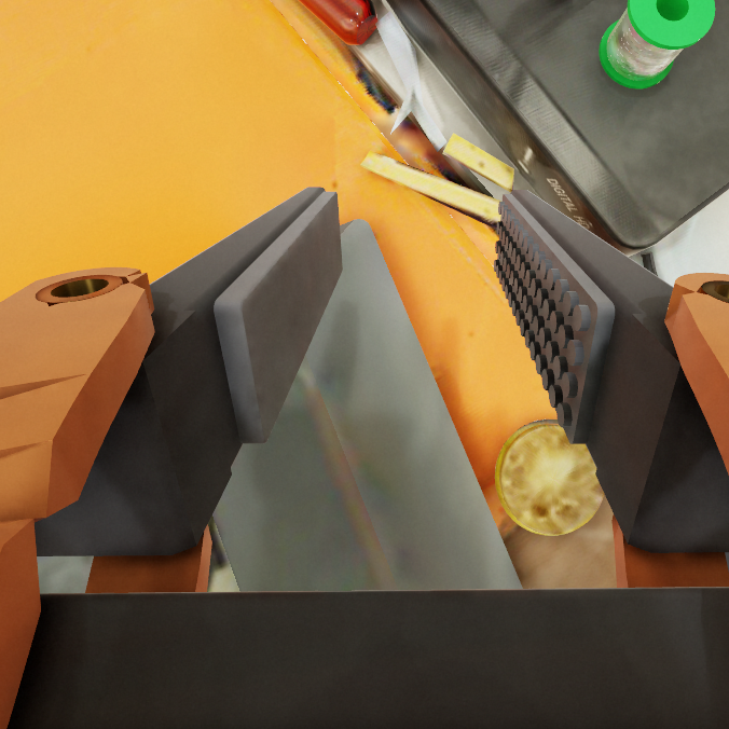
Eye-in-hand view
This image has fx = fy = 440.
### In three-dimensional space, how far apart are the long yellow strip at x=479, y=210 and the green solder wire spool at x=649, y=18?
10.4 cm

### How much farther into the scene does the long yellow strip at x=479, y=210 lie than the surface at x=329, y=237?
11.6 cm

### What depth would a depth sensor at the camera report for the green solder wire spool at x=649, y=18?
13.7 cm

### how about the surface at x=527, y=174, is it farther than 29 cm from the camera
No

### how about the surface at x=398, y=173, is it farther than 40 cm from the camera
No

